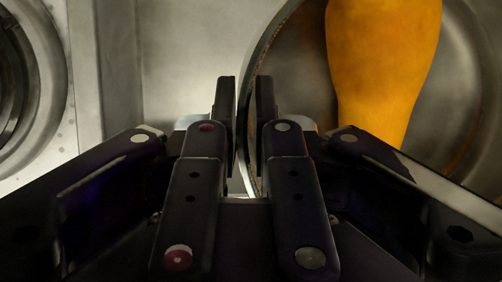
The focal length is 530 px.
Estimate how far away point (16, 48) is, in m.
0.271
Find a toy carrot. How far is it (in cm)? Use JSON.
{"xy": [399, 45], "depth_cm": 19.7}
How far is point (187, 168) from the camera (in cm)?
13.0
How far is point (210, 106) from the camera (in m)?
0.370
